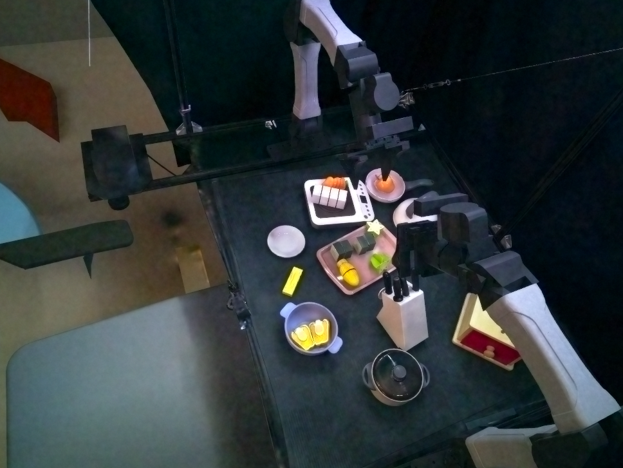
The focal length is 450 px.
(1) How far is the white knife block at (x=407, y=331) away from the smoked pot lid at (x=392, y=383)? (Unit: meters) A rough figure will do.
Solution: approx. 0.12 m
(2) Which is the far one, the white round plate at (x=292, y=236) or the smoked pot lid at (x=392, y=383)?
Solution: the white round plate
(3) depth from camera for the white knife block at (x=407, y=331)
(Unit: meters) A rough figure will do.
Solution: approx. 1.00 m
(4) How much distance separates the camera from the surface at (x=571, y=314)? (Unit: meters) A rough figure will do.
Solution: approx. 1.09 m
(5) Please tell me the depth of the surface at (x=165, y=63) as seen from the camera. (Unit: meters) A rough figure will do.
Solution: approx. 1.16 m
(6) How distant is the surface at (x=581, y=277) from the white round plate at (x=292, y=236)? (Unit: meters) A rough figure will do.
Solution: approx. 0.70 m
